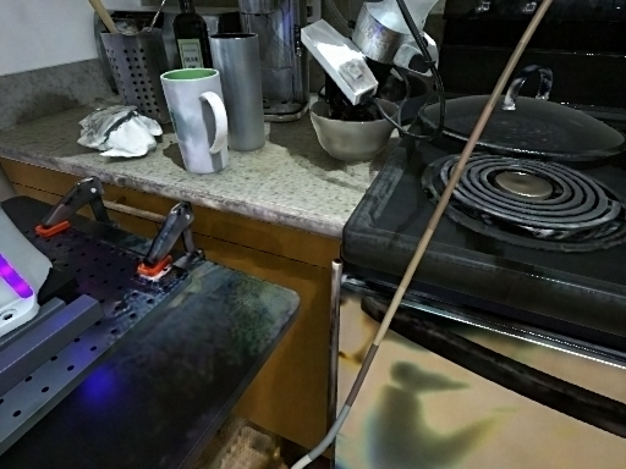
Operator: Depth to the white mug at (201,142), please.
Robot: 55.4 cm
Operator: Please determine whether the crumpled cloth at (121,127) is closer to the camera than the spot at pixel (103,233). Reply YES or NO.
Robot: NO
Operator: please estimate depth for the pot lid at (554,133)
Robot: 49.0 cm
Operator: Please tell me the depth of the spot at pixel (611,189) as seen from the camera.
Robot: 43.0 cm
